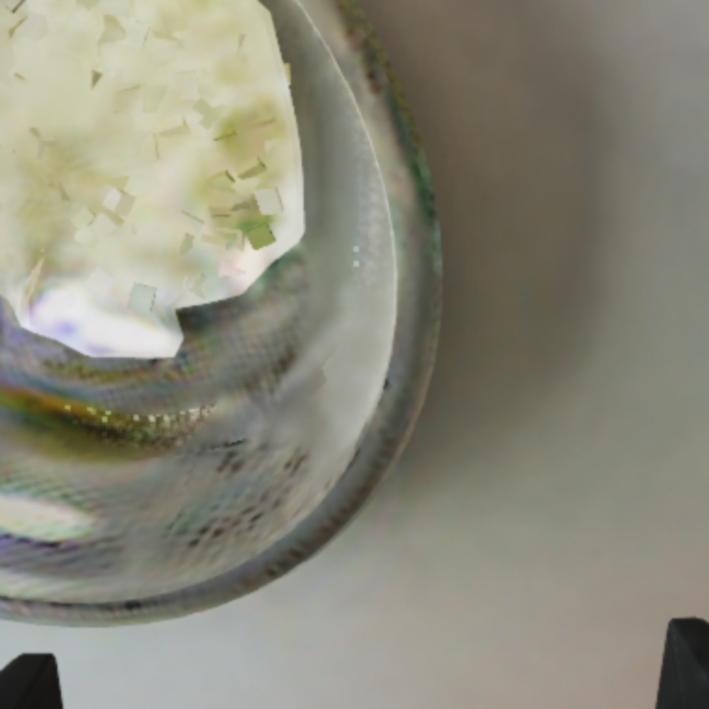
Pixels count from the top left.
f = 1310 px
* **the chopped food seen at <95, 137> distance from lens:** 202 millimetres.
* **depth to the spot at pixel <304, 267>:** 217 millimetres.
* **the spot at pixel <36, 323> z distance from camera:** 217 millimetres.
* **distance camera to the spot at pixel <430, 286>:** 170 millimetres.
* **camera-to-spot at pixel <400, 371> distance:** 177 millimetres.
